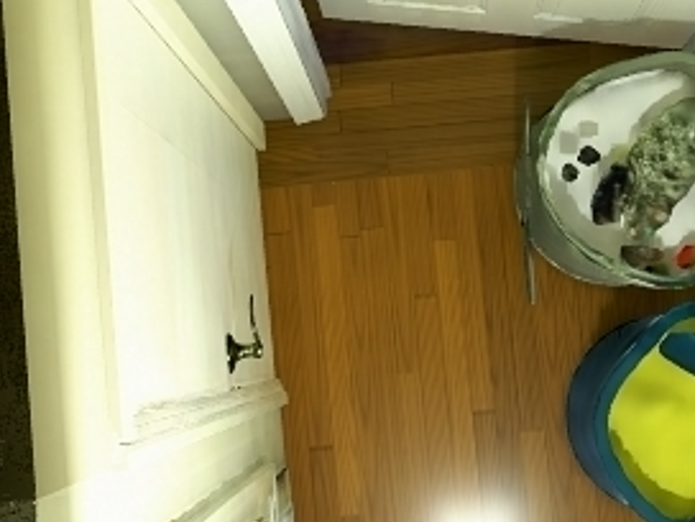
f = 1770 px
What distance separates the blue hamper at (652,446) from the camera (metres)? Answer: It's 3.53 m away.
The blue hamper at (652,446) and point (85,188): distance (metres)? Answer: 2.00 m or so.
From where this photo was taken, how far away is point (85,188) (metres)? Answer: I'd estimate 1.78 m.
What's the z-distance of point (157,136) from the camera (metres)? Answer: The depth is 2.36 m.
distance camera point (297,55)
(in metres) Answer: Close to 3.07 m.
